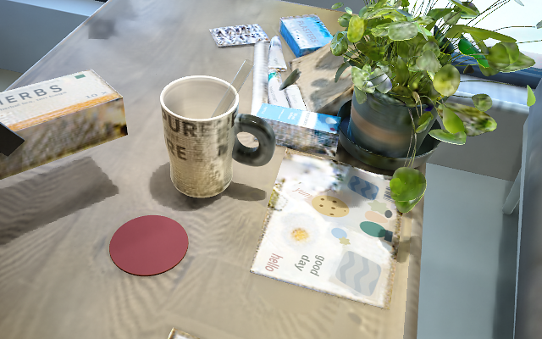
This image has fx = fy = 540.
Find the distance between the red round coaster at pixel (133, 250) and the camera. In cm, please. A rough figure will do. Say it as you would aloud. sixty-two centimetres
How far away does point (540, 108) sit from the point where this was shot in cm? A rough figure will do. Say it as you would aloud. one hundred thirty-two centimetres
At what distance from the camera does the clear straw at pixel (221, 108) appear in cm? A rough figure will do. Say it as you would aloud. sixty-four centimetres
